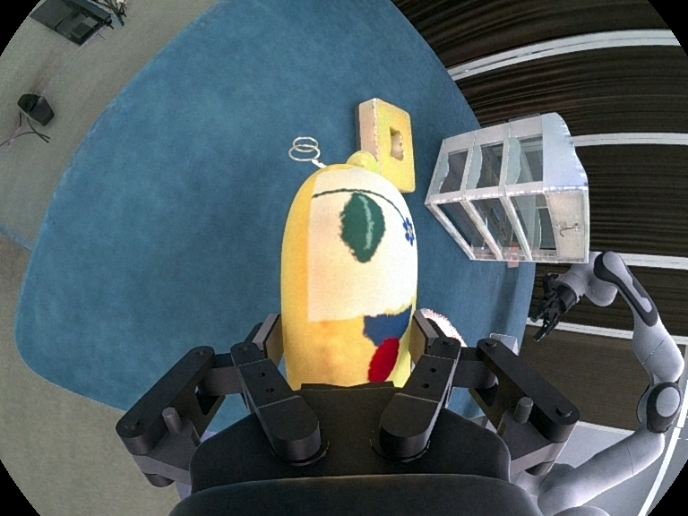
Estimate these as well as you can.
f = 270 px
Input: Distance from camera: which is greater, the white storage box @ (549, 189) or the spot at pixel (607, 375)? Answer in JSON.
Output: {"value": "spot at pixel (607, 375)"}
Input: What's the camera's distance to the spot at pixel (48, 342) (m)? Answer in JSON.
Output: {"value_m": 0.115}
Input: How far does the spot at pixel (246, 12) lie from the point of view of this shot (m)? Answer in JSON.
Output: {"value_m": 0.197}
